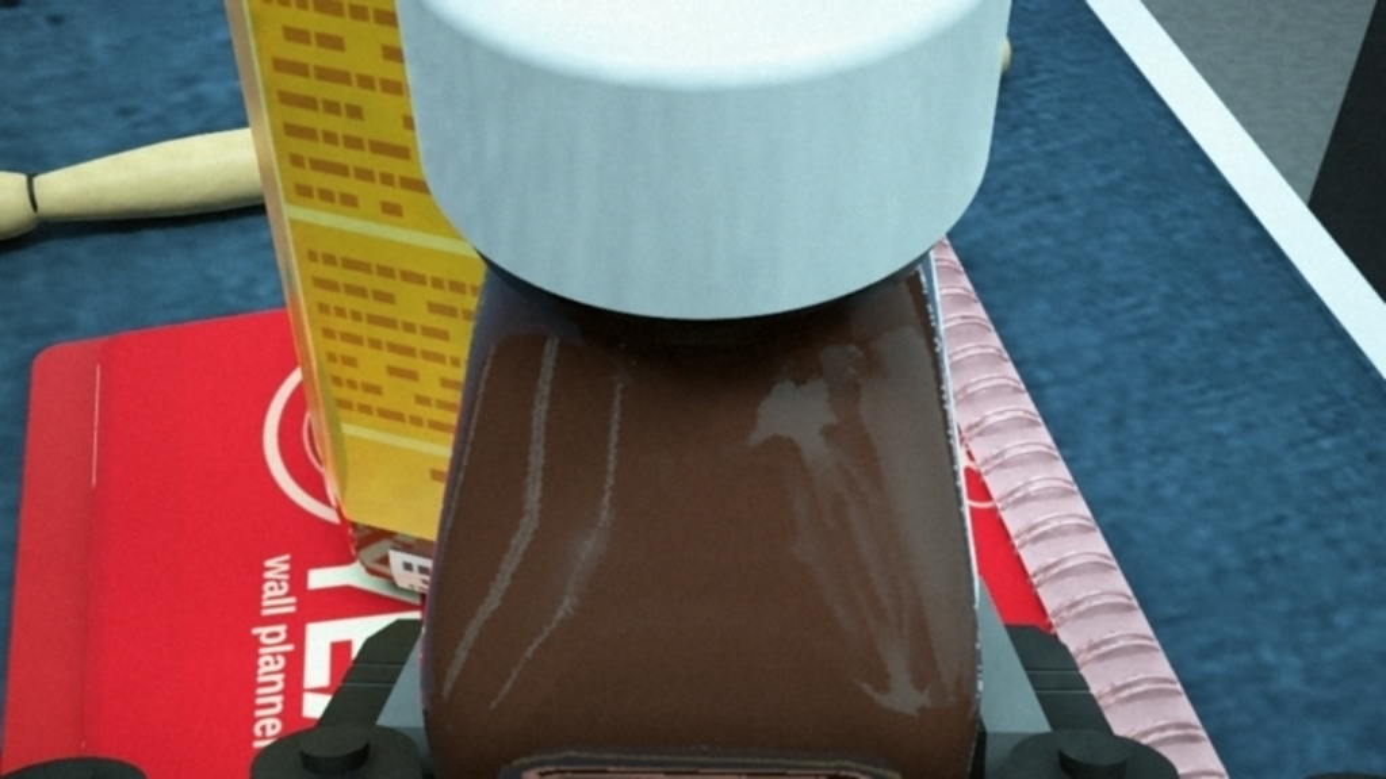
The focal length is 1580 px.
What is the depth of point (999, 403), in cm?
28.4
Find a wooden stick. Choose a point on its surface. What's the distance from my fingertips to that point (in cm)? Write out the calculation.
Where the fingertips would meet: at (715, 686), depth ≈ 15.5 cm
Wooden stick: at (163, 185), depth ≈ 32.6 cm
Ahead = object depth − fingertip depth = 32.6 − 15.5 = 17.1 cm
Right of the fingertips ≈ -11.2 cm
Down from the fingertips ≈ -7.1 cm
Straight-line distance = √(ahead² + right² + down²) = √(17.1² + (-11.2)² + (-7.1)²) = 21.6 cm
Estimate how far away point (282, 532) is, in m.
0.26
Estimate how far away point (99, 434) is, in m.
0.28
